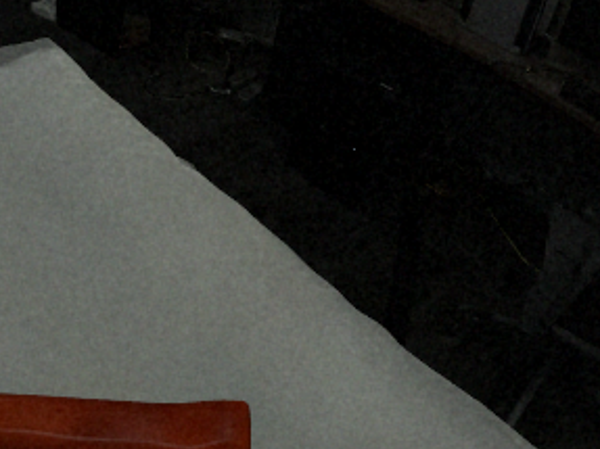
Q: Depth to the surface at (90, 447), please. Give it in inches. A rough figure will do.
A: The surface at (90, 447) has a depth from the camera of 4 in.
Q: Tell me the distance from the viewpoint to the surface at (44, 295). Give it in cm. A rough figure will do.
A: In camera coordinates, the surface at (44, 295) has a depth of 28 cm.
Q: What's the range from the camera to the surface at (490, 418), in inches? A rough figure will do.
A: The z-distance from the camera to the surface at (490, 418) is 10 in.
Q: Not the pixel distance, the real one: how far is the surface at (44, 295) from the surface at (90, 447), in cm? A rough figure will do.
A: Between the surface at (44, 295) and the surface at (90, 447), the distance is 22 cm.
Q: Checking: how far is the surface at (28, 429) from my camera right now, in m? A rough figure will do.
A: In camera coordinates, the surface at (28, 429) has a depth of 0.09 m.
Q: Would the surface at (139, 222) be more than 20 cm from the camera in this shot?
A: Yes
